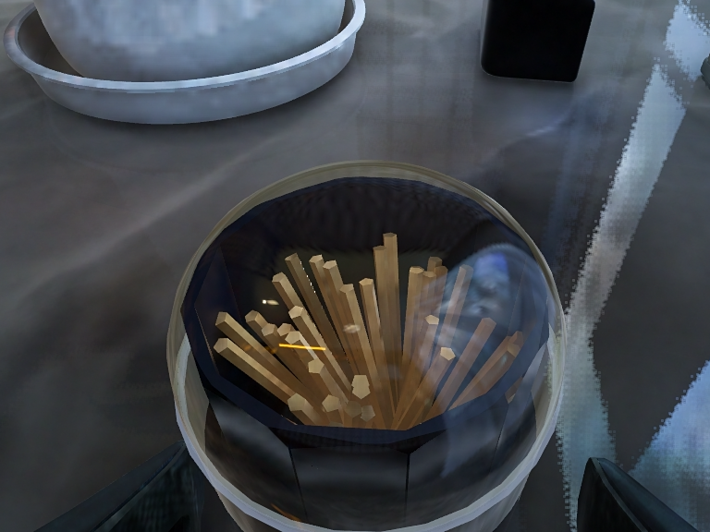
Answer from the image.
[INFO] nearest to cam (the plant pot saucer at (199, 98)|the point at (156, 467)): The point at (156, 467).
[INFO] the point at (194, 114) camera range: 8.5 inches.
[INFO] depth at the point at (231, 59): 8.4 inches.
